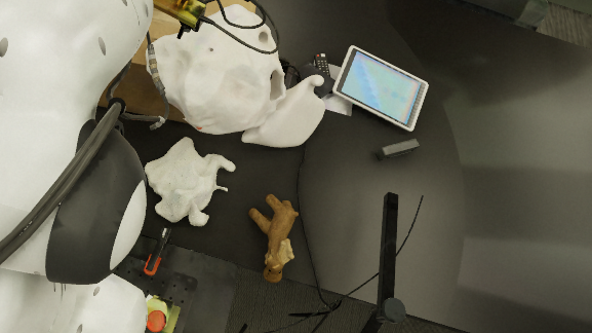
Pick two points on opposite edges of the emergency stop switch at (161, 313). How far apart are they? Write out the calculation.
Actual span: about 6.5 cm
Opposite edges: (155, 331), (166, 299)
Apparent span = sqrt((166 - 155)^2 + (331 - 299)^2) = 34 px
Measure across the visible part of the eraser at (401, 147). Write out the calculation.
Actual span: about 13.8 cm
Opposite edges: (375, 155), (418, 143)
Apparent span = sqrt((418 - 375)^2 + (155 - 143)^2) = 45 px
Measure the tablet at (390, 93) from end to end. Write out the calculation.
Actual span: about 28.7 cm
Opposite edges: (340, 68), (420, 108)
Apparent span = sqrt((420 - 340)^2 + (108 - 68)^2) = 89 px
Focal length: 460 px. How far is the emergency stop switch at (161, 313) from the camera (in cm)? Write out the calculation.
Depth = focal length * actual span / apparent span = 460 * 6.5 / 34 = 87.9 cm
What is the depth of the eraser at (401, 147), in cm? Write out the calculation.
Depth = focal length * actual span / apparent span = 460 * 13.8 / 45 = 141.1 cm
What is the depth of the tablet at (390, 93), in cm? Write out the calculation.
Depth = focal length * actual span / apparent span = 460 * 28.7 / 89 = 148.3 cm
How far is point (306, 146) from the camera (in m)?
1.36
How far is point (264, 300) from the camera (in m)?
1.84
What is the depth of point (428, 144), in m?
1.48
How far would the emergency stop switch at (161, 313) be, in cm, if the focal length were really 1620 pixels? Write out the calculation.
Depth = focal length * actual span / apparent span = 1620 * 6.5 / 34 = 309.7 cm
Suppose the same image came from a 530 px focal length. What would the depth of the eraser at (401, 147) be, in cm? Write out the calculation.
Depth = focal length * actual span / apparent span = 530 * 13.8 / 45 = 162.5 cm
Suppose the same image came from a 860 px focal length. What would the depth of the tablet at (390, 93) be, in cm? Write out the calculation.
Depth = focal length * actual span / apparent span = 860 * 28.7 / 89 = 277.3 cm
